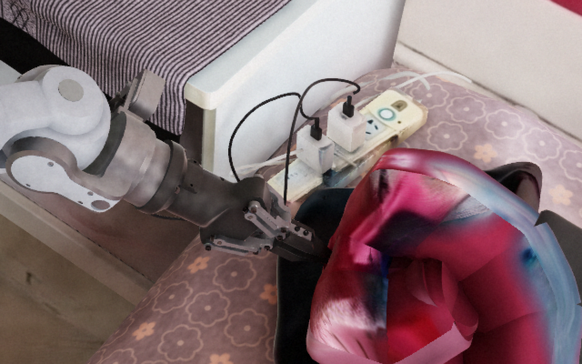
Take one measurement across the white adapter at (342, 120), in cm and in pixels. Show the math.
Real size ~ 5.3 cm
Edge pixels: (332, 108), (362, 143)
Size in the image = sqrt((362 - 332)**2 + (143 - 108)**2) = 46 px
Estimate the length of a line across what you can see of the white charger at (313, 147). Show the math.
Real size ~ 5.4 cm
Edge pixels: (302, 128), (327, 170)
Size in the image = sqrt((327 - 302)**2 + (170 - 128)**2) = 49 px
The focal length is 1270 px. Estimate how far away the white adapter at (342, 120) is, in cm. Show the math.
Distance from the camera = focal length * real size / size in the image = 1270 * 5.3 / 46 = 146.3 cm
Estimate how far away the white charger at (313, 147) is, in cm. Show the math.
Distance from the camera = focal length * real size / size in the image = 1270 * 5.4 / 49 = 140.0 cm
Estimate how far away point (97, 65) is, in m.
1.31
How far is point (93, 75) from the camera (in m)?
1.32
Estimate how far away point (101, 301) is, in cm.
189.4
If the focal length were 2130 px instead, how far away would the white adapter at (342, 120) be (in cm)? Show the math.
Distance from the camera = focal length * real size / size in the image = 2130 * 5.3 / 46 = 245.4 cm
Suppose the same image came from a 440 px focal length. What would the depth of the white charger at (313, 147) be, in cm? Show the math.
Distance from the camera = focal length * real size / size in the image = 440 * 5.4 / 49 = 48.5 cm
